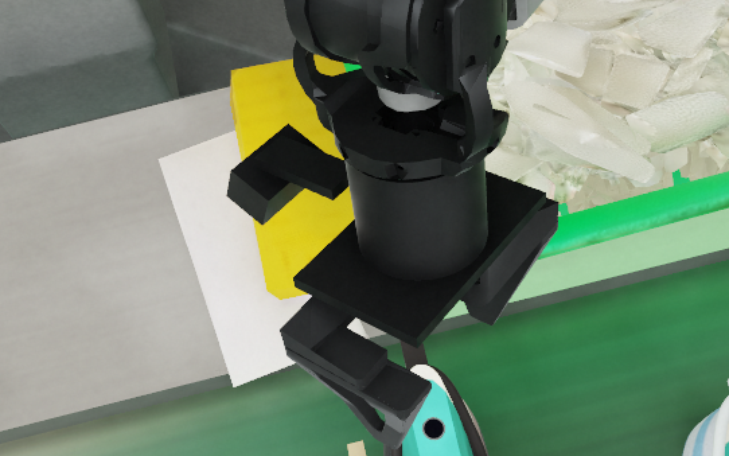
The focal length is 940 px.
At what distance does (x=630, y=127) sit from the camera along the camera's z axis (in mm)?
570

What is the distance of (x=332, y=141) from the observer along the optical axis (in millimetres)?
705

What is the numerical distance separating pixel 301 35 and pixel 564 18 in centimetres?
32.1

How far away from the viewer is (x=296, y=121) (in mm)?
713

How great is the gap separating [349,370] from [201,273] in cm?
31.3

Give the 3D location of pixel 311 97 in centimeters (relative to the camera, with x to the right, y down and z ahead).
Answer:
(-2.1, -5.3, 37.8)

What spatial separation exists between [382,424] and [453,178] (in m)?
0.144

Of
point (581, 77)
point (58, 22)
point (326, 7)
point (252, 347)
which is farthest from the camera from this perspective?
point (58, 22)

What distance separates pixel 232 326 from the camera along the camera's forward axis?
0.663 metres

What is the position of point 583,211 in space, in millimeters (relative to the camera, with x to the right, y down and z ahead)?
(130, -10, 562)

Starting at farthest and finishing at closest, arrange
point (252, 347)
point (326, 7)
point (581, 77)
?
1. point (252, 347)
2. point (581, 77)
3. point (326, 7)

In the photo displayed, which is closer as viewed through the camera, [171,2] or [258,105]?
[258,105]

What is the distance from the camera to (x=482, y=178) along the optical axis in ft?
1.246

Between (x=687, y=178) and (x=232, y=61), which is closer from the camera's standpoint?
(x=687, y=178)

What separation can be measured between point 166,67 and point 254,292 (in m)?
0.353

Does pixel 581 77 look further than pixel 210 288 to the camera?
No

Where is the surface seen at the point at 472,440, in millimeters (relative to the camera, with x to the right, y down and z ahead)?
(66, 130, 578)

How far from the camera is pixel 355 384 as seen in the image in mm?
390

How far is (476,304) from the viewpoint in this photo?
1.363ft

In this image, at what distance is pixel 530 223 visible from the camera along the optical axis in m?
0.435

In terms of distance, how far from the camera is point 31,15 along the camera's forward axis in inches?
30.56

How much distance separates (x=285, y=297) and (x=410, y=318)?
29.6 centimetres

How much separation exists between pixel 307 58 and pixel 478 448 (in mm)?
305
